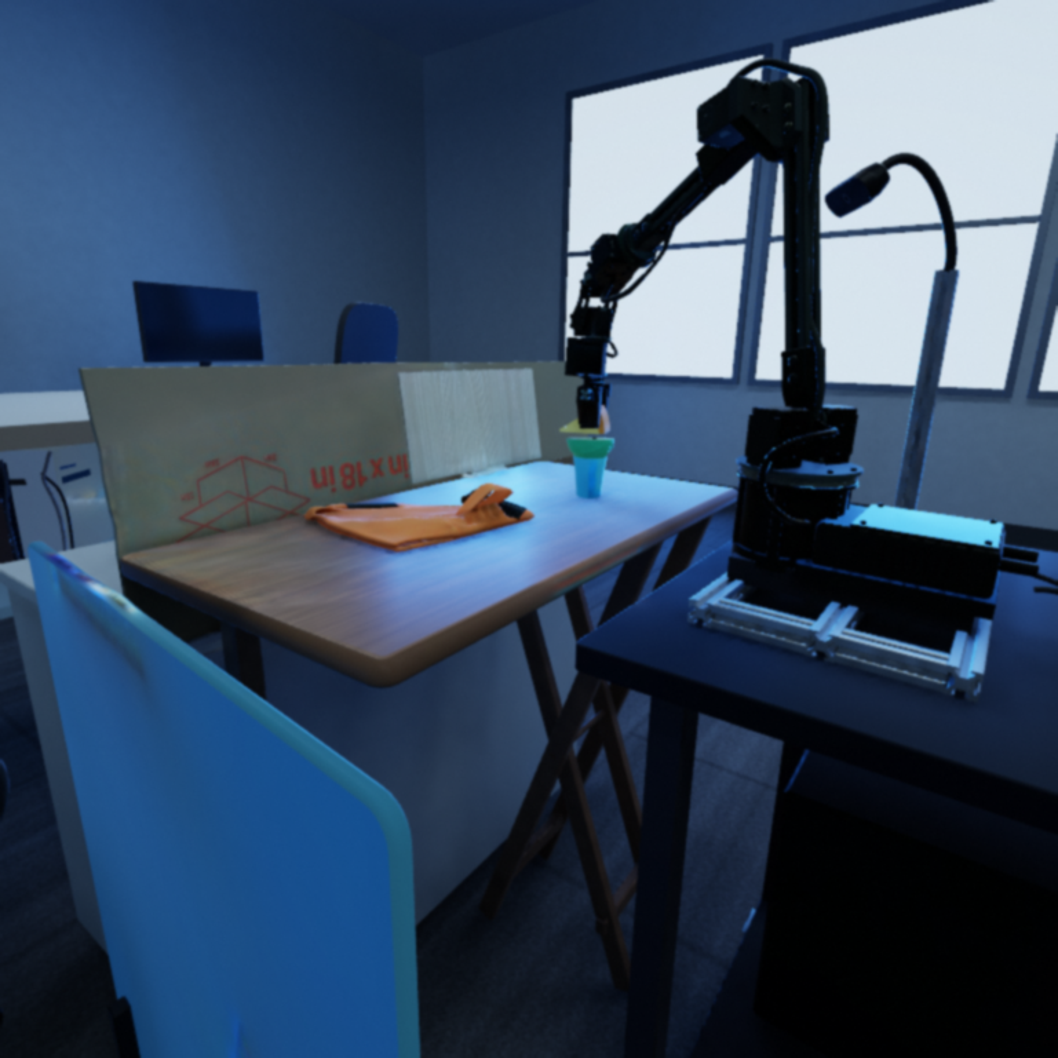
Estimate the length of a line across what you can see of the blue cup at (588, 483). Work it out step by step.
Real size ≈ 5.1 cm
Edge pixels: (588, 498), (590, 458)
Size in the image = √((590 - 588)² + (498 - 458)²) = 40 px
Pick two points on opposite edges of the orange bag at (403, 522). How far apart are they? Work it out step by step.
Real size ≈ 20.0 cm
Edge pixels: (334, 532), (522, 507)
Size in the image = √((522 - 334)² + (532 - 507)²) = 190 px
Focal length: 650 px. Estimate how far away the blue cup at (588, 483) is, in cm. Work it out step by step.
Depth = focal length · real size / size in the image = 650 · 5.1 / 40 = 82.9 cm
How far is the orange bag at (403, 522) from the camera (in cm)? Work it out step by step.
Depth = focal length · real size / size in the image = 650 · 20.0 / 190 = 68.4 cm
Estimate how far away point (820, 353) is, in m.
0.516
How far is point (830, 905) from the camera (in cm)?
72.8
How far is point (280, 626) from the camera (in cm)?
44.9
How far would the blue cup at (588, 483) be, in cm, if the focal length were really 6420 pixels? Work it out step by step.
Depth = focal length · real size / size in the image = 6420 · 5.1 / 40 = 818.5 cm
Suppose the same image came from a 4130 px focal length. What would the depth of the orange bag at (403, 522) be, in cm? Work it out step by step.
Depth = focal length · real size / size in the image = 4130 · 20.0 / 190 = 434.7 cm
